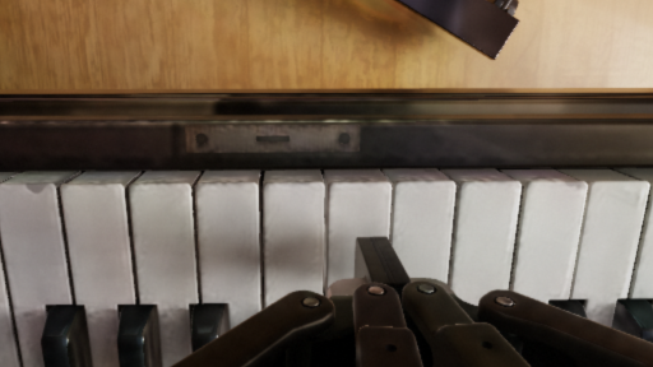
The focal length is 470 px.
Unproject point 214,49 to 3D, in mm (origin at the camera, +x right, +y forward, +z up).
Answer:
(-209, 868, 251)

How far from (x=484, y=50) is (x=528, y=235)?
2.285 feet

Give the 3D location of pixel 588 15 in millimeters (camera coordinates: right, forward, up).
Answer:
(486, 916, 313)

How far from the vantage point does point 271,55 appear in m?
0.880

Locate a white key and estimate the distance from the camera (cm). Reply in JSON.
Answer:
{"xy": [547, 251], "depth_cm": 18.4}

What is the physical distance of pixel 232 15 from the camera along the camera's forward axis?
2.812 feet

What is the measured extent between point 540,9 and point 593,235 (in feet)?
2.792

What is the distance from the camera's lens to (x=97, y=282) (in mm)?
172

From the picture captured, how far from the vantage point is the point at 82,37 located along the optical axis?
84.2cm

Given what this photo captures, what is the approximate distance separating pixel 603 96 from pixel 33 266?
0.243m

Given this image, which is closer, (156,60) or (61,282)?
(61,282)

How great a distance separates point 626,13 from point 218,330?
40.43 inches

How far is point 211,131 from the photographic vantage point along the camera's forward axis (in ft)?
0.585

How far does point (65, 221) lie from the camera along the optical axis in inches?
6.49

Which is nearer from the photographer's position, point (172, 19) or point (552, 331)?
point (552, 331)

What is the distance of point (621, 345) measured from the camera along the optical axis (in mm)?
107

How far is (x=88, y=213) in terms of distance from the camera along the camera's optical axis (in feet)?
0.540

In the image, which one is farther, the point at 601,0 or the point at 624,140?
the point at 601,0
